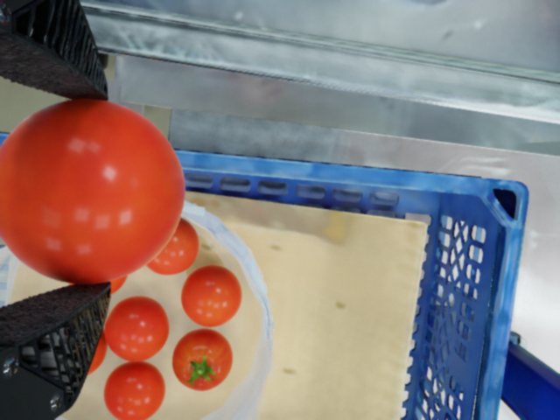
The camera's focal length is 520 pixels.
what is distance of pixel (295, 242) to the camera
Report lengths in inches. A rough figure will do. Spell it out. twenty-one inches
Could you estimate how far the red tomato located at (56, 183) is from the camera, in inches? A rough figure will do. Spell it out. six inches
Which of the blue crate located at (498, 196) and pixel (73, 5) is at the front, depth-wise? pixel (73, 5)
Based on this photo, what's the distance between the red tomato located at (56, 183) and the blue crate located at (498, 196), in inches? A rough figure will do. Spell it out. thirteen inches
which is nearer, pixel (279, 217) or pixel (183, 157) pixel (183, 157)
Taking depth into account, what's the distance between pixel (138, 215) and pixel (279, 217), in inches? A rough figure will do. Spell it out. fifteen inches
